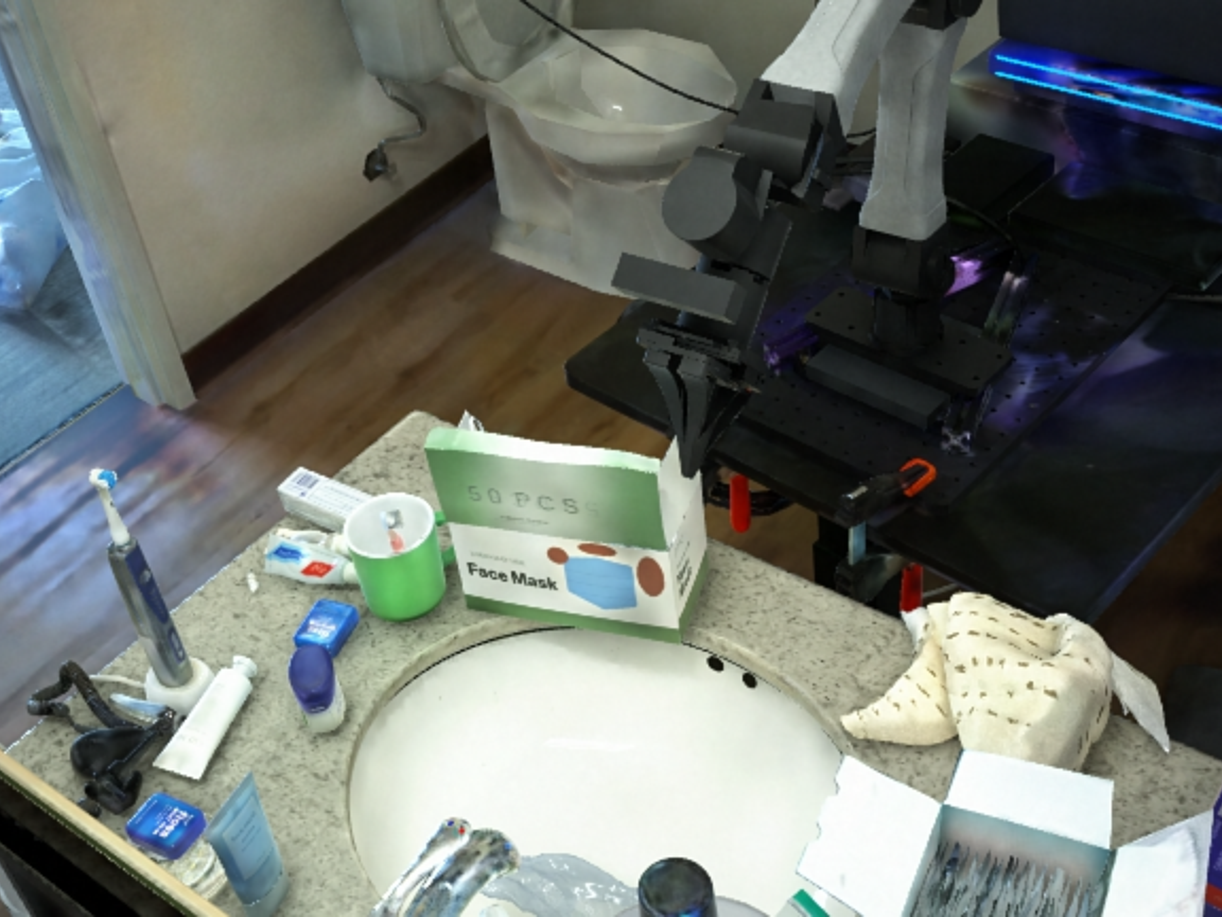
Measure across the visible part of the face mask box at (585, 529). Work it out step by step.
True size ≈ 21.8 cm
Endpoints: (443, 514), (706, 543)
Size in the image = √((706 − 443)² + (543 − 514)²) = 265 px
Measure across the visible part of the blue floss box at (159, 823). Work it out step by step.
True size ≈ 5.2 cm
Endpoints: (137, 813), (197, 840)
Size in the image = √((197 − 137)² + (840 − 813)²) = 66 px
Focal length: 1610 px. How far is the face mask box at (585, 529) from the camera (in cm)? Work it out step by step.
Depth = focal length × true size ÷ size in the image = 1610 × 21.8 ÷ 265 = 132.4 cm
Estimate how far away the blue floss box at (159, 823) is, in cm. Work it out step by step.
Depth = focal length × true size ÷ size in the image = 1610 × 5.2 ÷ 66 = 126.8 cm
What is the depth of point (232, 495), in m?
2.850
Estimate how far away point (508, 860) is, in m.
1.097
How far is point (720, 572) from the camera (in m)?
1.368
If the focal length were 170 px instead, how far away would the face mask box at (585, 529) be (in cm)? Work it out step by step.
Depth = focal length × true size ÷ size in the image = 170 × 21.8 ÷ 265 = 14.0 cm
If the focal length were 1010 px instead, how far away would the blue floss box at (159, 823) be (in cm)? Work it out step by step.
Depth = focal length × true size ÷ size in the image = 1010 × 5.2 ÷ 66 = 79.6 cm
